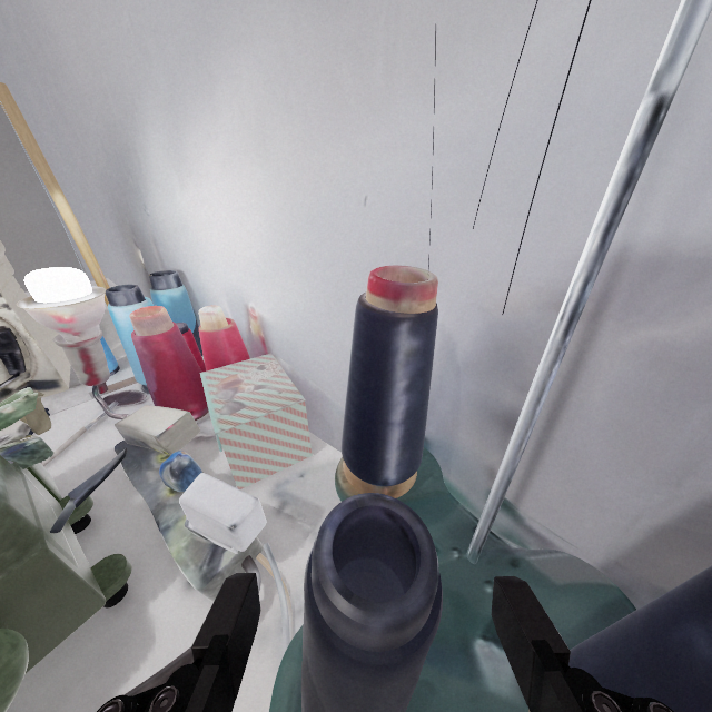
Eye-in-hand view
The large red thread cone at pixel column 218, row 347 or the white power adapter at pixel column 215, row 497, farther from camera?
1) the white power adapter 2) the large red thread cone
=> 2) the large red thread cone
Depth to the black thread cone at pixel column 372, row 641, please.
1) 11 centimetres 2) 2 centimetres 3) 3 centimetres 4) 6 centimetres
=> 4) 6 centimetres
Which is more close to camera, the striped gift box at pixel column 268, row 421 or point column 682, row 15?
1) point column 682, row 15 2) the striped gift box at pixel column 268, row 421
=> 1) point column 682, row 15
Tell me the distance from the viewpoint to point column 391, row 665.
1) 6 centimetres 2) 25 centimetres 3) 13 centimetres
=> 1) 6 centimetres
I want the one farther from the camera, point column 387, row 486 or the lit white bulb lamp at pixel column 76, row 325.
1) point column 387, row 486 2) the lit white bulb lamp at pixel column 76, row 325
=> 2) the lit white bulb lamp at pixel column 76, row 325
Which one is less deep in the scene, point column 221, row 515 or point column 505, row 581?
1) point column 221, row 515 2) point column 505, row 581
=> 2) point column 505, row 581
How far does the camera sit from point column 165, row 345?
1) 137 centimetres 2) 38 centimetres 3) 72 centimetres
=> 2) 38 centimetres
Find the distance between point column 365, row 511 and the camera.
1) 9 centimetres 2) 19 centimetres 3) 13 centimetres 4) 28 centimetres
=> 1) 9 centimetres
